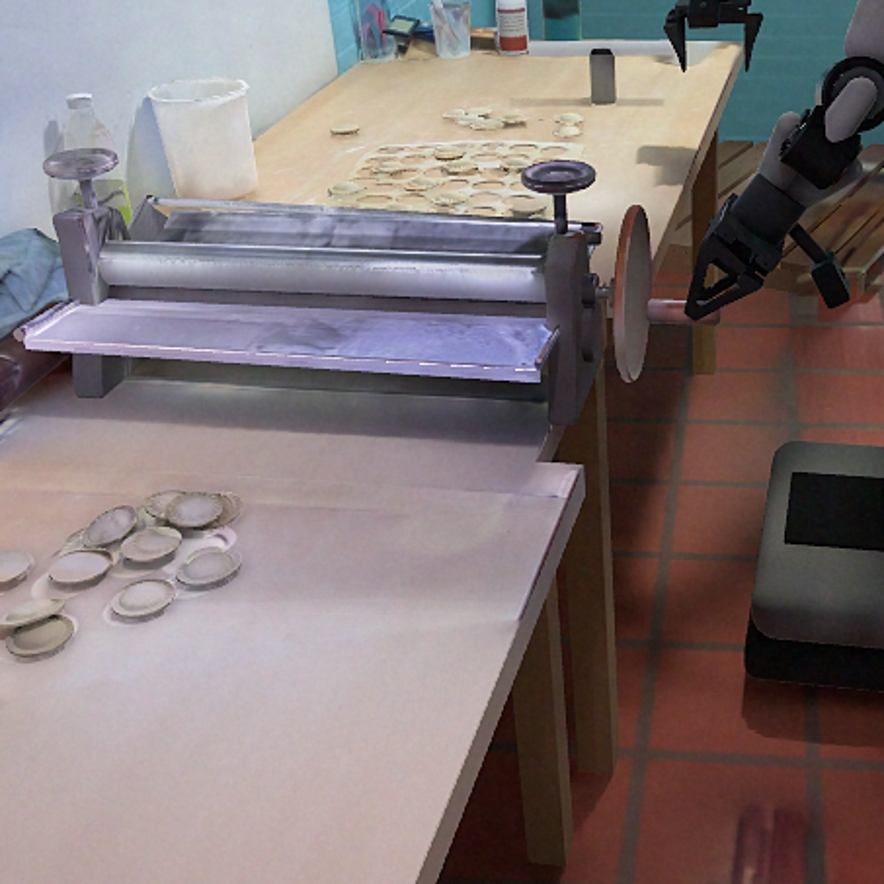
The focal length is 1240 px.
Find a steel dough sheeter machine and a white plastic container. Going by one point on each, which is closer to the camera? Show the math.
Steel dough sheeter machine: at (369, 315), depth: about 116.9 cm
White plastic container: at (184, 120), depth: about 163.7 cm
Comparison: 116.9 < 163.7
Answer: steel dough sheeter machine
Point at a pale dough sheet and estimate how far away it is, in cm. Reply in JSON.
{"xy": [469, 155], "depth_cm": 186.3}
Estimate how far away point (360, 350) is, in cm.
109.5
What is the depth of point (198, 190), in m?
1.682
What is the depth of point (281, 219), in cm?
130.6
